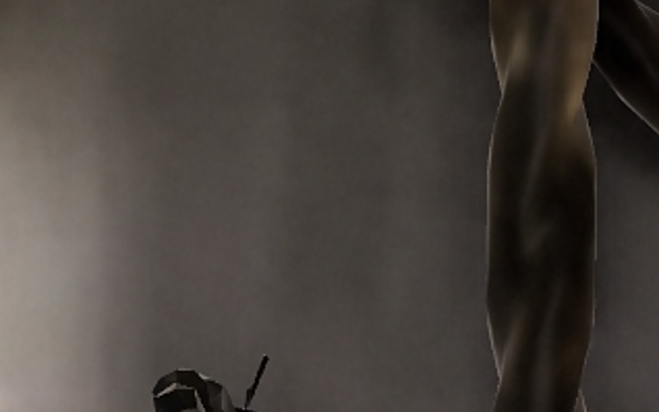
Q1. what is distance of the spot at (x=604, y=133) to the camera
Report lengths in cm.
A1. 11.9cm

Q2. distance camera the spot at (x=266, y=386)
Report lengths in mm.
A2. 122mm

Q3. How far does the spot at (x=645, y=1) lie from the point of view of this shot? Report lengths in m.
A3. 0.118m

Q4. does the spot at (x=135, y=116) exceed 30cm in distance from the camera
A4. No

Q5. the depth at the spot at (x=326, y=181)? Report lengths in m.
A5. 0.121m

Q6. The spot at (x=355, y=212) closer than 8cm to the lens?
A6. No

